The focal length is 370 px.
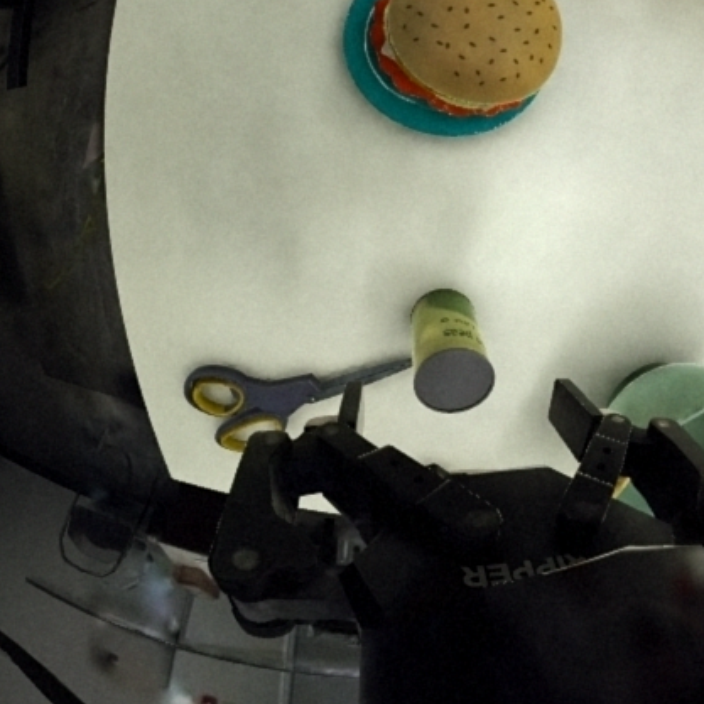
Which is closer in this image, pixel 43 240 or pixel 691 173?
pixel 691 173

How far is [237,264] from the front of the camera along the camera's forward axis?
0.221m

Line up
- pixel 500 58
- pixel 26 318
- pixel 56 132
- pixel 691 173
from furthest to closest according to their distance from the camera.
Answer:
pixel 26 318
pixel 56 132
pixel 691 173
pixel 500 58

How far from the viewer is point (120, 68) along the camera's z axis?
14.4cm

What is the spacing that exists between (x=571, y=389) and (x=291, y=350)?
0.182m

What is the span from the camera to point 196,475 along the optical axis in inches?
15.05

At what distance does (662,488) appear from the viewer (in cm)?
8.8

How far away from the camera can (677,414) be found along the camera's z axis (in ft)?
0.540

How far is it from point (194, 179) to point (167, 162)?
0.069 ft

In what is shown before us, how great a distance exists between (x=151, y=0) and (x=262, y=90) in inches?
3.77

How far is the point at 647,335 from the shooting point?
22.4 centimetres

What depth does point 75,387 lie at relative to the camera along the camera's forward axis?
4.976 feet

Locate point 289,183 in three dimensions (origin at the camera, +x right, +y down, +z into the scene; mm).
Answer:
(-35, -91, 188)

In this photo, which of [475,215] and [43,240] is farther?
[43,240]

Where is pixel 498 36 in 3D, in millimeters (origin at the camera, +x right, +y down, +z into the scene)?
(44, -100, 82)

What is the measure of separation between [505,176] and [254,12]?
161 mm

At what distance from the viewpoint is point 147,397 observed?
0.309 m
